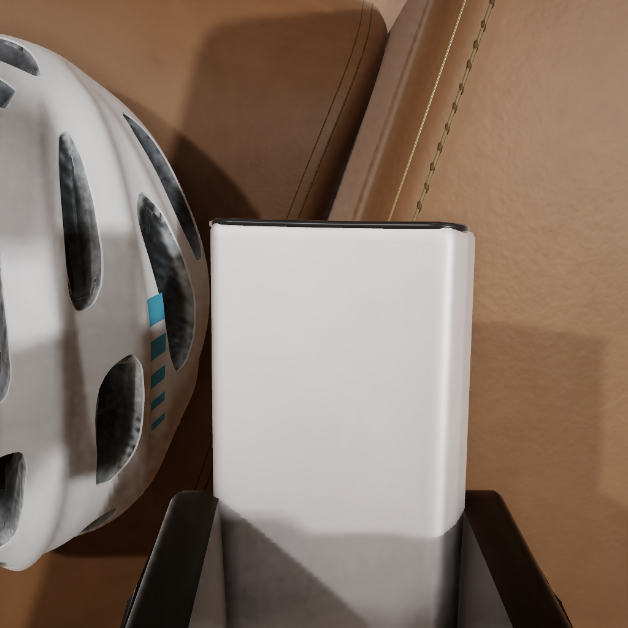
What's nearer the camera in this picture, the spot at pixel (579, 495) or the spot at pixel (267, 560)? The spot at pixel (267, 560).
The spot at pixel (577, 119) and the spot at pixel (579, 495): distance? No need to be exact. 8 cm.
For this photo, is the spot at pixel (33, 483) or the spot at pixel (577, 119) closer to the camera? The spot at pixel (577, 119).
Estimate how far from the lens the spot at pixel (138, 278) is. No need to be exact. 27 cm.
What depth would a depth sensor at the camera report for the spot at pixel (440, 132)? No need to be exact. 13 cm.
